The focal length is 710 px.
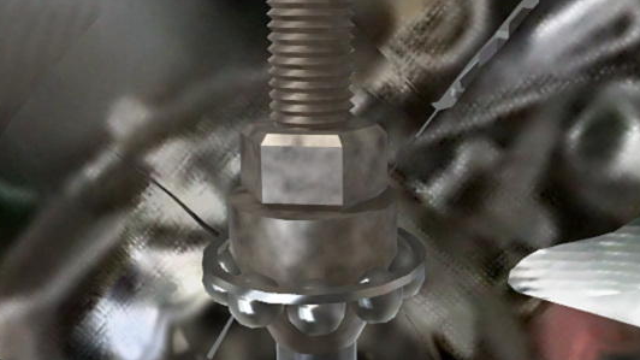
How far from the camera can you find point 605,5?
105 mm

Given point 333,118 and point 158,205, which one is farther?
point 158,205

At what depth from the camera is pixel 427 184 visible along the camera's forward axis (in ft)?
0.370

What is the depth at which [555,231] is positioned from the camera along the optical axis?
11.1cm

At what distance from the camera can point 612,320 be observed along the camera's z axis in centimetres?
11.6

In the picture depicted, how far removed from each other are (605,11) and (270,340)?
0.075 m

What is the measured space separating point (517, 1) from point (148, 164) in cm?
6.4

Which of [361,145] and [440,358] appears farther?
[440,358]

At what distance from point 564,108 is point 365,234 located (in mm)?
53

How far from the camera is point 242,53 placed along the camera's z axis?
10.8 centimetres

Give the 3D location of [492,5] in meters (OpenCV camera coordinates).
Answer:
(0.027, -0.027, 0.109)

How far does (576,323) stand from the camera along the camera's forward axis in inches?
4.59

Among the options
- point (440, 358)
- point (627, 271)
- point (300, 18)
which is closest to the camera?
point (300, 18)

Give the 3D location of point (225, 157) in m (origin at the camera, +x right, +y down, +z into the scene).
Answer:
(-0.015, -0.004, 0.114)

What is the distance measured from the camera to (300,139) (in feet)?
0.231

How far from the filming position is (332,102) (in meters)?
0.073

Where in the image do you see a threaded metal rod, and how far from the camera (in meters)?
(318, 294), 0.069 meters
